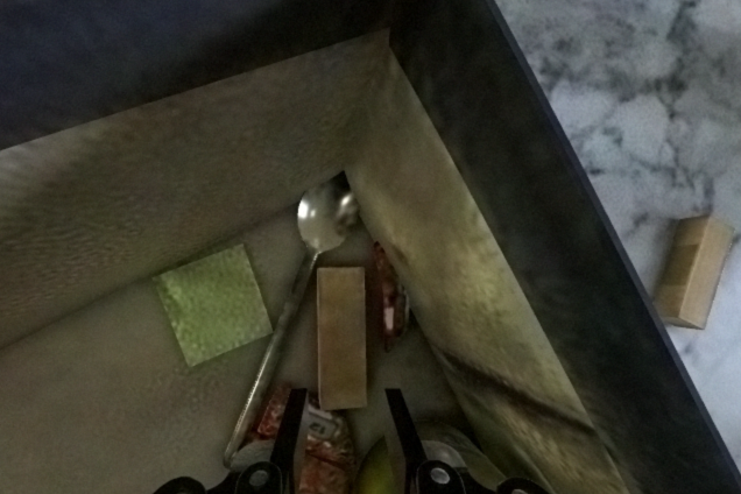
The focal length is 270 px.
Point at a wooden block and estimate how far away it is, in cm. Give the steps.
Pixel: (336, 385)
Edges: (340, 268), (342, 408)
Size in the image = √((342 − 340)² + (408 − 268)²) = 140 px
True size ≈ 7.3 cm
Distance = focal length × true size ÷ size in the image = 270 × 7.3 ÷ 140 = 14.1 cm
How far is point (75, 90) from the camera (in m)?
0.048
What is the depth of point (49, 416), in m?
0.134
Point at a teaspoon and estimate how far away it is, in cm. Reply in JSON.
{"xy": [322, 209], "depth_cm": 15.1}
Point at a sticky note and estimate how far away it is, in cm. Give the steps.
Pixel: (228, 316)
Edges: (197, 261), (232, 349)
Size in the image = √((232 − 197)² + (349 − 261)²) = 95 px
True size ≈ 5.1 cm
Distance = focal length × true size ÷ size in the image = 270 × 5.1 ÷ 95 = 14.5 cm
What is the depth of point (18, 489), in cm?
13.1
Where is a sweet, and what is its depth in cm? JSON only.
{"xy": [395, 318], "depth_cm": 15.1}
